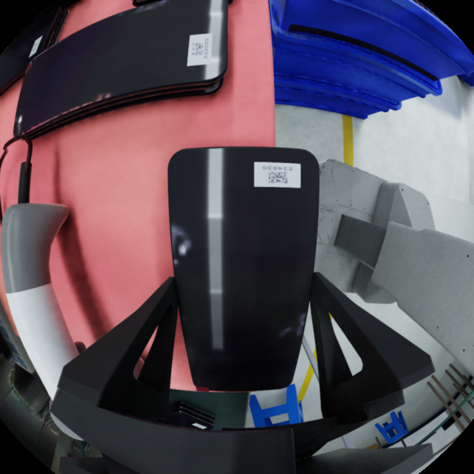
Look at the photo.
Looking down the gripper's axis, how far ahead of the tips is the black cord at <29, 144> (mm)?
About 24 mm, forward only.
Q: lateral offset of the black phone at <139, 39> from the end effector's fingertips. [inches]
Close to 2.3 in to the left.
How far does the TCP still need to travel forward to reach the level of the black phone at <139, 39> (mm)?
49 mm or so.
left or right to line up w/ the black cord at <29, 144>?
Looks like left.
